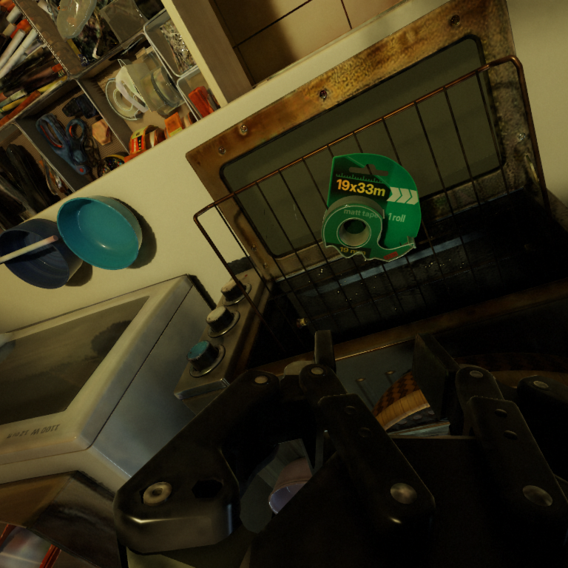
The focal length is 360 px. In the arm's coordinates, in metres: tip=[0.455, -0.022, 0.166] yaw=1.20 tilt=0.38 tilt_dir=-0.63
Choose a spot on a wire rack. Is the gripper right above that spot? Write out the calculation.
Wire rack: at (441, 89)
Where the gripper would land: (362, 184)
Gap right in the picture ≈ 0.056 m
Gap up in the picture ≈ 0.083 m
Picture right, in the arm's axes = (cos(yaw), sin(yaw)) = (cos(1.20), sin(1.20)) = (0.362, 0.932)
Picture up, in the arm's axes = (-sin(yaw), cos(yaw)) = (-0.932, 0.362)
Move = gap right × picture right + gap up × picture up = 0.056 × (0.362, 0.932) + 0.083 × (-0.932, 0.362) = (-0.057, 0.082) m
Target = tip + move = (0.455, -0.022) + (-0.057, 0.082) = (0.398, 0.060) m
Length of the move = √((-0.057)² + 0.082²) = 0.100 m
Lined up (within 0.02 m)? 0.100 ≥ 0.02, so no
